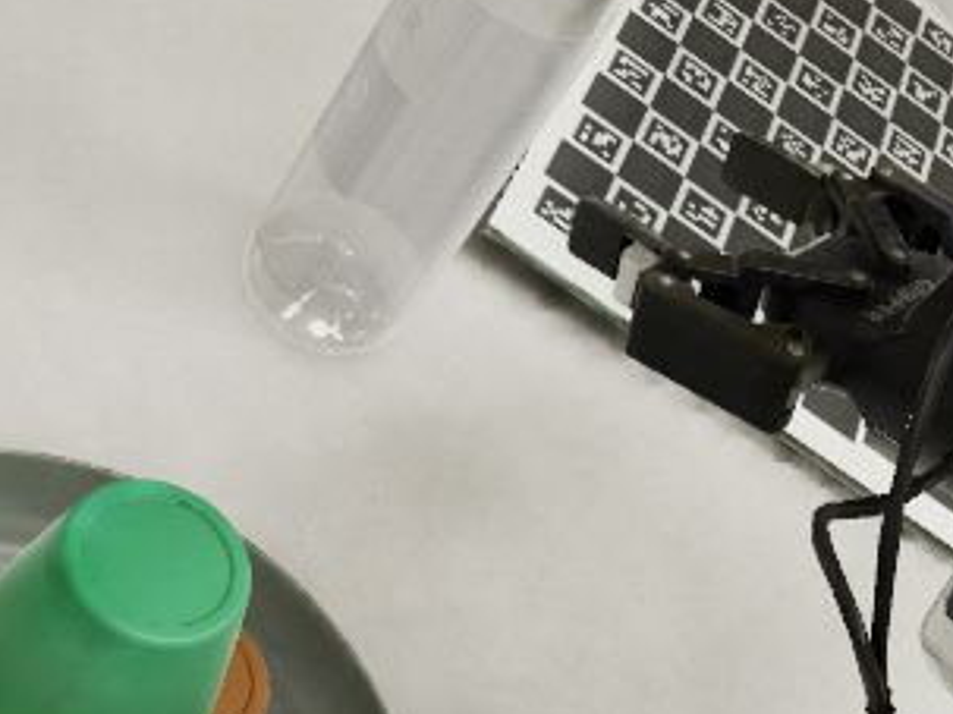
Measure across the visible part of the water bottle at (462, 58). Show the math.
Physical size ≈ 7.1 cm
Edge pixels: (385, 6), (549, 116)
Size in pixels = √((549 - 385)² + (116 - 6)²) = 197 px
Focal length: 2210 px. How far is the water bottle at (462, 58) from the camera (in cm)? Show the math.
Distance from the camera = focal length × physical size / size in pixels = 2210 × 7.1 / 197 = 79.6 cm
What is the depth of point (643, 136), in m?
1.038
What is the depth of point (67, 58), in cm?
91.2
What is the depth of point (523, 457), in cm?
89.1
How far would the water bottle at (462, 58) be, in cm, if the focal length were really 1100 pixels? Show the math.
Distance from the camera = focal length × physical size / size in pixels = 1100 × 7.1 / 197 = 39.6 cm
